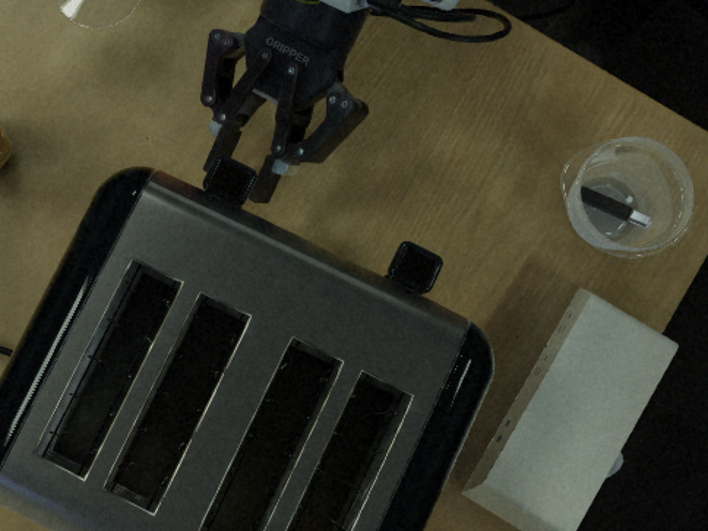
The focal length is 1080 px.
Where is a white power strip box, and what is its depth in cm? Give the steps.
Position in the image: (601, 401)
Edges: (510, 525), (631, 316)
Apparent size = sqrt((631 - 510)^2 + (525 - 316)^2) = 241 px
Real size ≈ 18.3 cm
Depth = focal length * real size / apparent size = 1080 * 18.3 / 241 = 82.0 cm
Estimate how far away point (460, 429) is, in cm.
68.5
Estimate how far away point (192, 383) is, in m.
0.79
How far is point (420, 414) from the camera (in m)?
0.68
